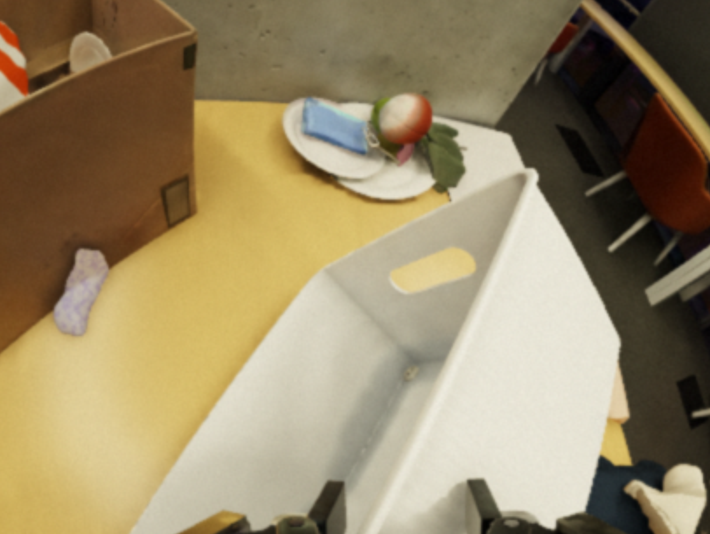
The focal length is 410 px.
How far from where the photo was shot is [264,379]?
15.48 inches

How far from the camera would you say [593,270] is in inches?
69.97

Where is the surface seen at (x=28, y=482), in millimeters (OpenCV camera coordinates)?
(-361, 216, 307)

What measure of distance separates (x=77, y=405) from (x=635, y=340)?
207.0cm

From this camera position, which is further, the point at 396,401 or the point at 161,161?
the point at 396,401

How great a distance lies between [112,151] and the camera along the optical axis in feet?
1.116

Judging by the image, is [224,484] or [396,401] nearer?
[224,484]

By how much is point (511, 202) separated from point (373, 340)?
0.257 metres

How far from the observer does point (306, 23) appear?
21.97 inches

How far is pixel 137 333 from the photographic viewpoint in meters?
0.428

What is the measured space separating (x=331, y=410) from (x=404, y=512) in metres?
0.305

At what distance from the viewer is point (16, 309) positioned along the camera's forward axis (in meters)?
0.352

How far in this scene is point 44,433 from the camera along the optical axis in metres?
0.340

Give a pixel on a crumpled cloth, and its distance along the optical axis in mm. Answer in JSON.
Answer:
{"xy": [74, 307], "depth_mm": 398}

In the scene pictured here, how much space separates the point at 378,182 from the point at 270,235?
0.197m

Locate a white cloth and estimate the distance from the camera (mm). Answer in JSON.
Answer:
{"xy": [674, 510], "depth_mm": 308}

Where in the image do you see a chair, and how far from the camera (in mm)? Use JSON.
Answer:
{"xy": [679, 163], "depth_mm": 1361}

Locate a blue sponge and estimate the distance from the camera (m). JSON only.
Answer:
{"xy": [340, 123], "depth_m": 0.641}

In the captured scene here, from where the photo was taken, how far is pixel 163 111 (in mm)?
355

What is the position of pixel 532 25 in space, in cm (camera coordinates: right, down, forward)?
(29.0, -42.5, 58.6)

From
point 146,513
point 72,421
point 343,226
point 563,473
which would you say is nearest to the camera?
point 563,473
